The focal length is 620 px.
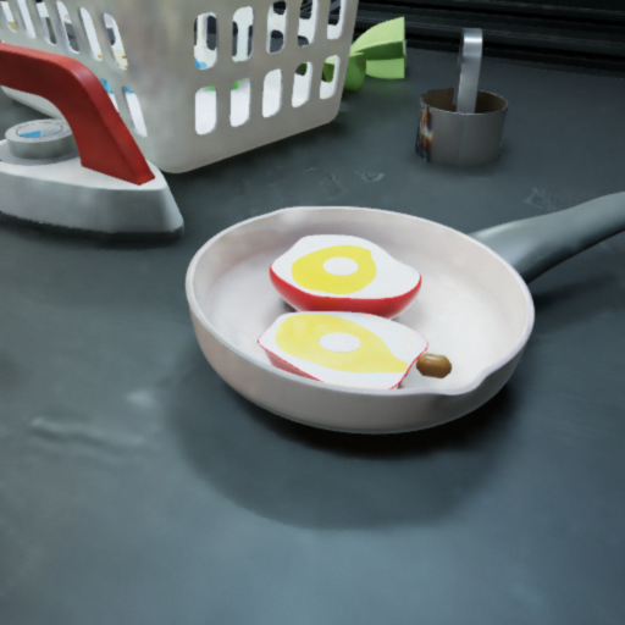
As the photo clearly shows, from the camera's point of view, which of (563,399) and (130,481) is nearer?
(130,481)

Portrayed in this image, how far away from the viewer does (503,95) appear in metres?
0.495

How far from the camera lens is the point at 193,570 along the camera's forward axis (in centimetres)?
15.9

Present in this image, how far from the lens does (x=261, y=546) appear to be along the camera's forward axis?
165 mm

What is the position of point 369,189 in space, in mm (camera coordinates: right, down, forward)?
(32, -68, 348)

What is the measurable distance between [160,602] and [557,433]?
0.128 metres

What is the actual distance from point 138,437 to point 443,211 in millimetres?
202

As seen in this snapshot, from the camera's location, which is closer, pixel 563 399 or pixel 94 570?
pixel 94 570

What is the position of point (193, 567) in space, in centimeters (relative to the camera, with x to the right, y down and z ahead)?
(-3.1, 6.5, 16.0)

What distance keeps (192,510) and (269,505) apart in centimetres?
2.1

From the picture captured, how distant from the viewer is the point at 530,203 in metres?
0.336

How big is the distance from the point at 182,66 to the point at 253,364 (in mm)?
206

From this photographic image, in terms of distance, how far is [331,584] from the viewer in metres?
0.157

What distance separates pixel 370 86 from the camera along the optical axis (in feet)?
1.684

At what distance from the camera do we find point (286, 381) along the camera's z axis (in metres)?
0.168

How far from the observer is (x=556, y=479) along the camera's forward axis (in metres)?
0.184

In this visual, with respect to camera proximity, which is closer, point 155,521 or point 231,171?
point 155,521
